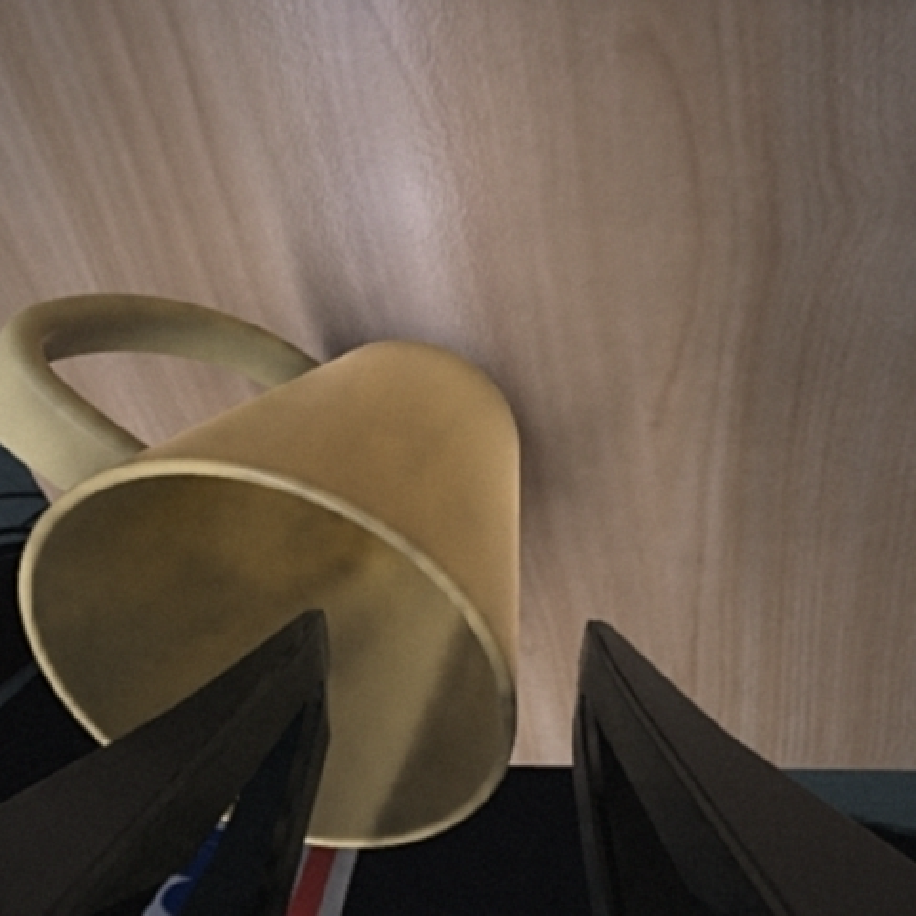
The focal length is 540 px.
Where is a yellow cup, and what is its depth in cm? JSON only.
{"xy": [302, 472], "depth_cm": 7.4}
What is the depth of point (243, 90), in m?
0.142
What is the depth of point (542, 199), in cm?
14.2
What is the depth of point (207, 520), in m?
0.136
